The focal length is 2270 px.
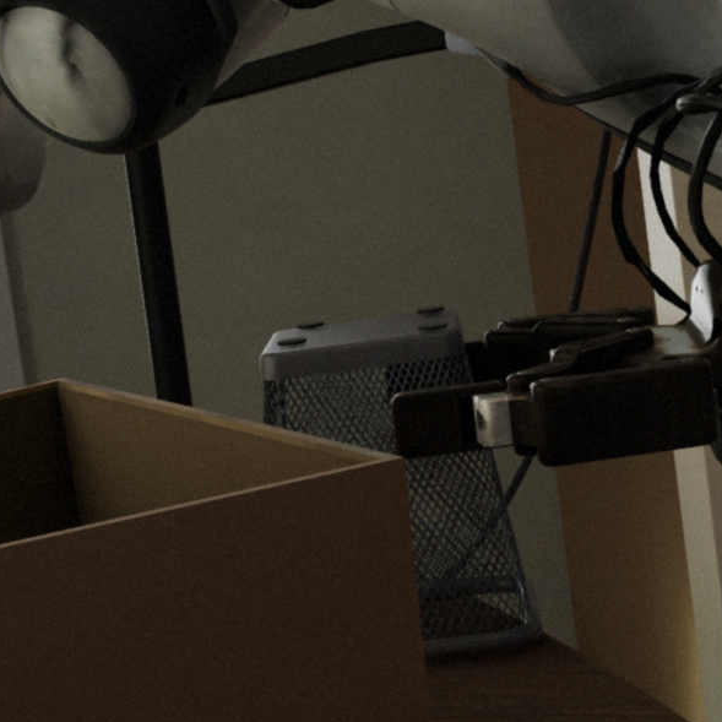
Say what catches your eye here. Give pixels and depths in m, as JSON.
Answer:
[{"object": "gray bin", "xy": [402, 331], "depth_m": 0.783}, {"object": "brown cardboard box", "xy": [218, 673], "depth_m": 0.567}]

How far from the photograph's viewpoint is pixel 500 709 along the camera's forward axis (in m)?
0.71

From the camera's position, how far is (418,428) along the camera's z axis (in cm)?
75.1

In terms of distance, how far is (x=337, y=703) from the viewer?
58.4 centimetres

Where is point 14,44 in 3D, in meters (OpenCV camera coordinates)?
(-0.144, -0.131, 0.936)

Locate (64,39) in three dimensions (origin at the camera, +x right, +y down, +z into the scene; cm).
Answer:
(-12.1, -13.1, 92.2)

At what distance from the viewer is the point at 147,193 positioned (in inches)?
66.63

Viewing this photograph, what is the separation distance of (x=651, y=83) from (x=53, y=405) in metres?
0.28

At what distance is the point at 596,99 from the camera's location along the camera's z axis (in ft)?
2.94

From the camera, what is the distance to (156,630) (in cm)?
55.8

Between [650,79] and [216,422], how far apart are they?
29.5 centimetres

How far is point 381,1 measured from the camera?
0.91 m

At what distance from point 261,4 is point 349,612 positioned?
0.44m

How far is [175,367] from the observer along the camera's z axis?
1714 mm
